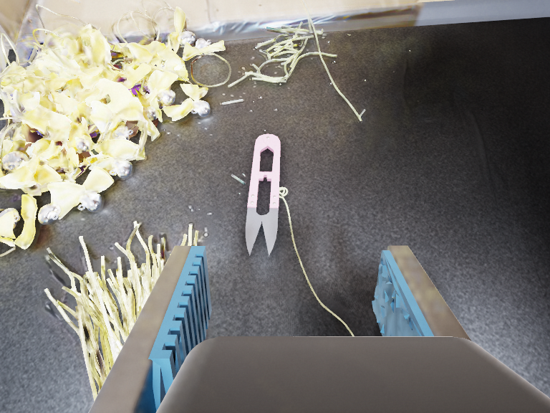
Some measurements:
depth from camera for the pink thread snips at pixel (268, 140) The camera is 0.311 metres from the pink thread snips at pixel (268, 140).
How far away from the viewer does the yellow bow at pixel (87, 193) sit? Close to 0.279 metres.
Is the spot at (203, 269) farther from the camera than the spot at (374, 149), or is it the other way around? The spot at (374, 149) is further.
What's the distance from my viewpoint to the spot at (54, 377)? The camera is 0.232 metres from the spot at (54, 377).
Compared with the spot at (463, 80), is the spot at (208, 184) closer to the camera? yep
Depth of the spot at (181, 363) from the viewer? Close to 0.078 metres.
